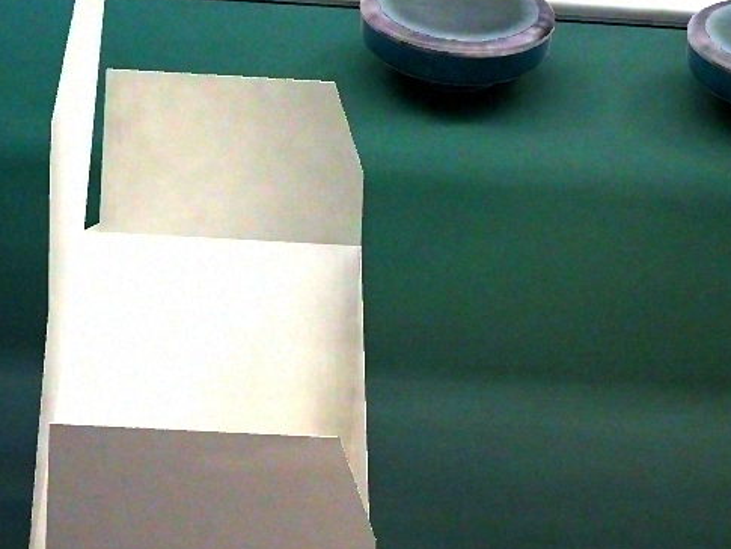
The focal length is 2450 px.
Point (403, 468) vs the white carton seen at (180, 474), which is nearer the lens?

The white carton seen at (180, 474).

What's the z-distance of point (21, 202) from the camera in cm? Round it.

Approx. 61 centimetres.

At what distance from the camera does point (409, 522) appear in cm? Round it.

Approx. 51 centimetres.

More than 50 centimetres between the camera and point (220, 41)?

Yes.

